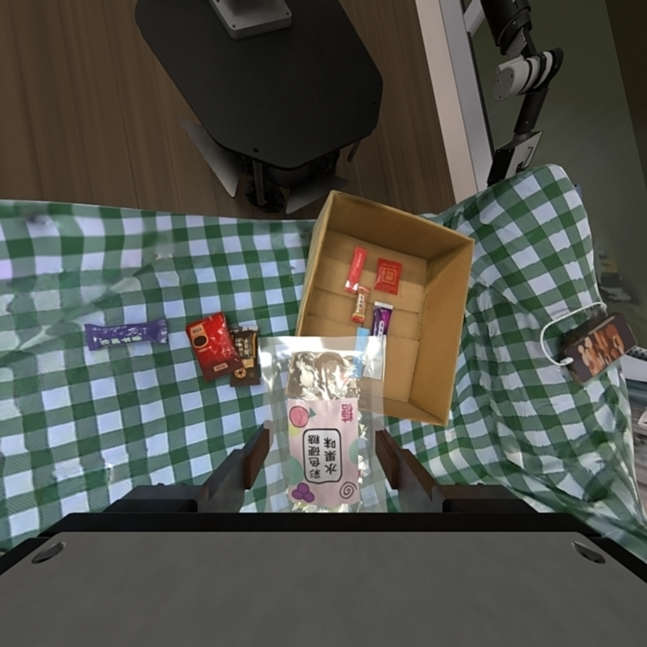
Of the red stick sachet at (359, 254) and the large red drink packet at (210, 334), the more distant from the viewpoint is the red stick sachet.
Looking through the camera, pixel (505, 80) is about 0.455 m away.
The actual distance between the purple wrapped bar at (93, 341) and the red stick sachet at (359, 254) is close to 0.477 m.
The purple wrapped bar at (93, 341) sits 0.307 m from the camera.
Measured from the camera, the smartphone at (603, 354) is 0.352 m away.
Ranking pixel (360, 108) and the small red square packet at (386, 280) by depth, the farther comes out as pixel (360, 108).
